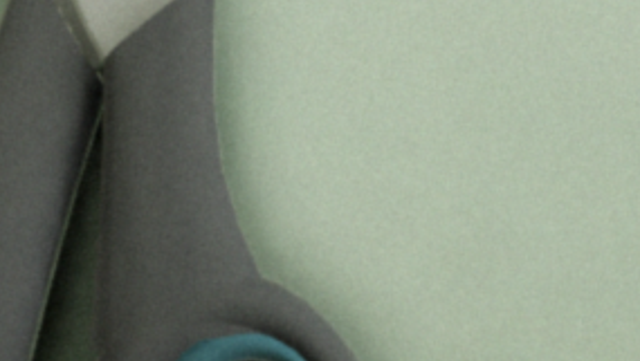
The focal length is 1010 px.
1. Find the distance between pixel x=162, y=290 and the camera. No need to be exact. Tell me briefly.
The depth is 12 centimetres.
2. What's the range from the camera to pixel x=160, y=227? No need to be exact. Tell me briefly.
I'd say 12 centimetres.
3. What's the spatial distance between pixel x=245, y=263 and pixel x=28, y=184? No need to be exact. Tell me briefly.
My estimate is 3 centimetres.
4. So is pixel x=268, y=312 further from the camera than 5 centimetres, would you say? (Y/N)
Y.
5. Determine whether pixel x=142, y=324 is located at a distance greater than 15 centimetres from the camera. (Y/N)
N.
